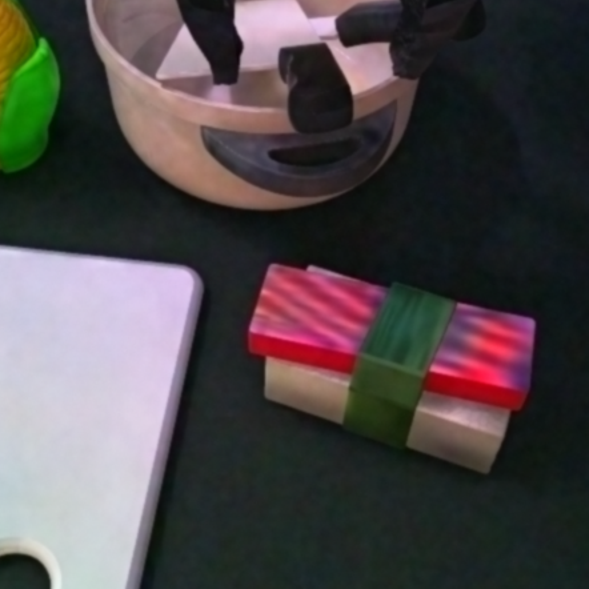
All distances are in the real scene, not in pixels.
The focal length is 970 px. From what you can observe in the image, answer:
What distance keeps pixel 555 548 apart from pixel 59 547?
0.438ft

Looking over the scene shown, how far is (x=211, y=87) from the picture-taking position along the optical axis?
368mm

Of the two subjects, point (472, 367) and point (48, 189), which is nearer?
point (472, 367)

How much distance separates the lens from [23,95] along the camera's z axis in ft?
1.00

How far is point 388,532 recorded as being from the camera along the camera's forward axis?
27.0cm

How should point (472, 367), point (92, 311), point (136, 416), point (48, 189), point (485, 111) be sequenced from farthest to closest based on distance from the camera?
point (485, 111) → point (48, 189) → point (92, 311) → point (136, 416) → point (472, 367)

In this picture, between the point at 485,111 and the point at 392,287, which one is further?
the point at 485,111

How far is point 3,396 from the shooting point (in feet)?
0.93

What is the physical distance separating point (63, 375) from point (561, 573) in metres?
0.15

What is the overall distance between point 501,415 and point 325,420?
2.11 inches

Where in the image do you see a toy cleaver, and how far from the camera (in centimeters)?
(312,68), 25.5 centimeters

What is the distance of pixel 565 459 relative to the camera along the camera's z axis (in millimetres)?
285

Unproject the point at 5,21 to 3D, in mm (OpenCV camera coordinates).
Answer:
(-87, -82, 293)

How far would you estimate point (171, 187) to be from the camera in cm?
34.2

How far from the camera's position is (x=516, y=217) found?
13.41 inches

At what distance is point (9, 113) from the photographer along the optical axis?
307 mm

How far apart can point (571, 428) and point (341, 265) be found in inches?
3.56

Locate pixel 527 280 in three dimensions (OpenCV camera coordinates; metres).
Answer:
(0.079, -0.005, 0.324)
